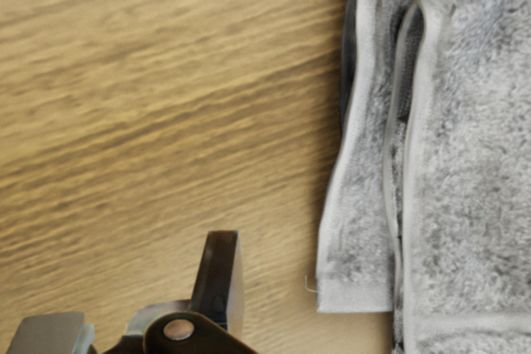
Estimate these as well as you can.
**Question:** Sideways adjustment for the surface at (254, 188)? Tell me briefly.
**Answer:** 4 cm left, roughly.

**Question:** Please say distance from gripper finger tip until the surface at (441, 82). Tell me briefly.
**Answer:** The gap is 6 cm.

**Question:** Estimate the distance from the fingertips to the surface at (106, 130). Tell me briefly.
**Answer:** The fingertips are 11 cm from the surface at (106, 130).

